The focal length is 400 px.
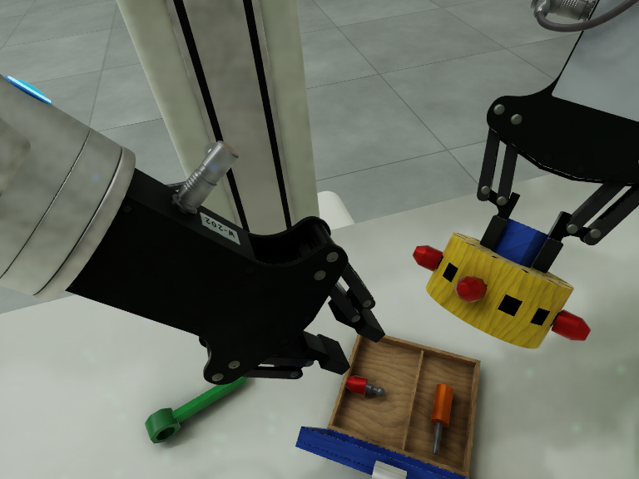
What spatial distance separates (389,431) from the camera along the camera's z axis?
0.941 feet

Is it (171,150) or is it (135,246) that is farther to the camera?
(171,150)

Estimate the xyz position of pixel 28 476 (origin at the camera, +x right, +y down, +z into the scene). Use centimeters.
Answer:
(-20.8, 16.9, 28.7)

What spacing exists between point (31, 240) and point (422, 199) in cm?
152.1

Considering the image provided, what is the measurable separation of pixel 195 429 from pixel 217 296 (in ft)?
0.63

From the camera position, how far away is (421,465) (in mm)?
261

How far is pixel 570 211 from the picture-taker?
0.43 metres

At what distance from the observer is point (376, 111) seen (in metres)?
2.01

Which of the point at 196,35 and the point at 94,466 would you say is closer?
the point at 94,466

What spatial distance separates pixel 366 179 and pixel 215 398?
4.656ft

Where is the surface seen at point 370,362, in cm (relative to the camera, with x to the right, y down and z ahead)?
(4.1, 9.9, 32.3)

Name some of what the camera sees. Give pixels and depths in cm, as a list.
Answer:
- yellow cylinder [523, 317]: 19.8 cm
- peg [427, 259]: 23.1 cm

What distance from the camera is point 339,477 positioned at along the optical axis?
27.2cm

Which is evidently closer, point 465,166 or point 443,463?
point 443,463

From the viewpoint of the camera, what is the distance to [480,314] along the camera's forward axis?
20.3 cm

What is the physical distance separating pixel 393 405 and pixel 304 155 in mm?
439

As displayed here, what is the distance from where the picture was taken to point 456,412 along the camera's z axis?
11.51 inches

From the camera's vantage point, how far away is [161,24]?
45.8 cm
